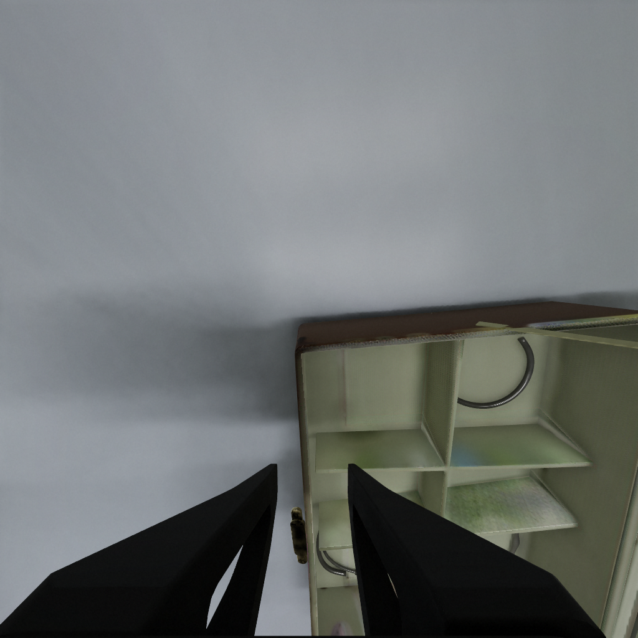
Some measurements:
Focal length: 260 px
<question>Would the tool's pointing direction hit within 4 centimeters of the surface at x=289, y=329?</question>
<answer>No</answer>
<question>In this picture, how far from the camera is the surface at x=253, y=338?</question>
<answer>About 17.9 centimeters</answer>
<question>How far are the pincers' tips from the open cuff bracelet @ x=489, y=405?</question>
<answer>About 14.3 centimeters</answer>
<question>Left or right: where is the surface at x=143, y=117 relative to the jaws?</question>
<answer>Left</answer>
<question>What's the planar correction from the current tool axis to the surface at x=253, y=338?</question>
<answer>4.2 centimeters to the left, 4.7 centimeters up</answer>
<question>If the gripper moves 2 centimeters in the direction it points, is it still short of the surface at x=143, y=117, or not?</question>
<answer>Yes</answer>
